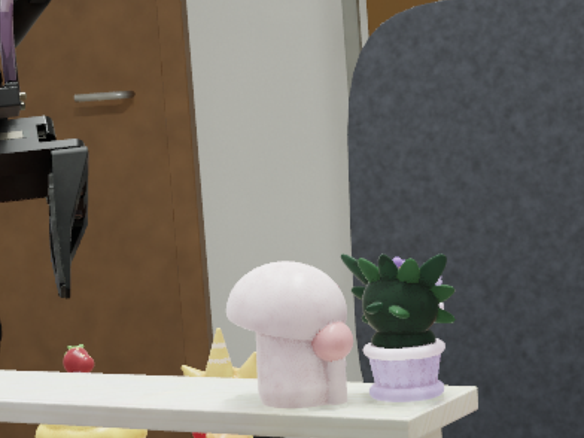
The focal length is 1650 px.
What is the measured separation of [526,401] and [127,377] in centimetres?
127.4

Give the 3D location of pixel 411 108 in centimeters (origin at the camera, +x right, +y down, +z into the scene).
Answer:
(14.6, -13.5, 201.1)

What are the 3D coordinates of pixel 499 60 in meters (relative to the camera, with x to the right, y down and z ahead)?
(0.250, -0.191, 1.990)

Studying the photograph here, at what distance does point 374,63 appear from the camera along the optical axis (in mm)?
2025

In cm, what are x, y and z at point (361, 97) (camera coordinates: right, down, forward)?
(8.5, -14.9, 202.6)

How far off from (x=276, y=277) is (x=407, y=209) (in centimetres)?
136.6

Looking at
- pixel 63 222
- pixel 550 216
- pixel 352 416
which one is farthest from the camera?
pixel 550 216

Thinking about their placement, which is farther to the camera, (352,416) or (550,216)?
(550,216)

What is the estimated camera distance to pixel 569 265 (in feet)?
6.422

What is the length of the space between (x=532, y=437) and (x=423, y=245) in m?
0.262

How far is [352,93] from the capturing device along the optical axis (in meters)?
2.029

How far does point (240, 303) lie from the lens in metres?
0.652

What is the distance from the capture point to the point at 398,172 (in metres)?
2.011

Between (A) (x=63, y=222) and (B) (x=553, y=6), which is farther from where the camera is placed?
(B) (x=553, y=6)

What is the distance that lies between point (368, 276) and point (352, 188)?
137.4 centimetres

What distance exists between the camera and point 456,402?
650 mm

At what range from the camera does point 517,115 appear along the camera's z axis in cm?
198.1

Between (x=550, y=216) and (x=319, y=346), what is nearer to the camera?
(x=319, y=346)

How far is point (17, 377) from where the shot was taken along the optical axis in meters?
0.764

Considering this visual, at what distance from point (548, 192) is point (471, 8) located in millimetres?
243

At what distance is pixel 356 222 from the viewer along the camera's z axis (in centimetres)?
201.9

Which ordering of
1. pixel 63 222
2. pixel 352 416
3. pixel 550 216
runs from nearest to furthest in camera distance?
pixel 352 416 < pixel 63 222 < pixel 550 216

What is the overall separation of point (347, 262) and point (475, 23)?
1379 mm
